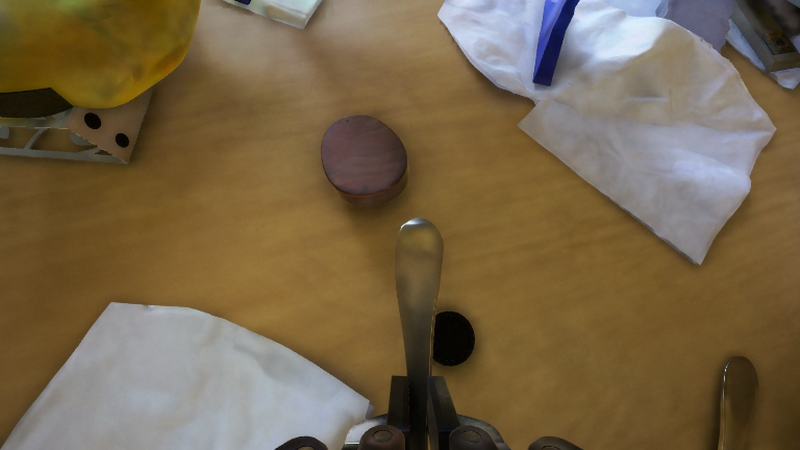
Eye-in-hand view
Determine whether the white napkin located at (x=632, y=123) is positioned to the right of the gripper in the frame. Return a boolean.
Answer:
True
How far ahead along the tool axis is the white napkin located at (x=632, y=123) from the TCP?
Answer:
95 millimetres.
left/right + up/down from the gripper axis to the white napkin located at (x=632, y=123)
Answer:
Right 186 millimetres, up 169 millimetres.
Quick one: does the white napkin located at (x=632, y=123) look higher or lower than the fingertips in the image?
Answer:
Higher.
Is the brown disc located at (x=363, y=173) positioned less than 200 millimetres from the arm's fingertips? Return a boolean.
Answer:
True
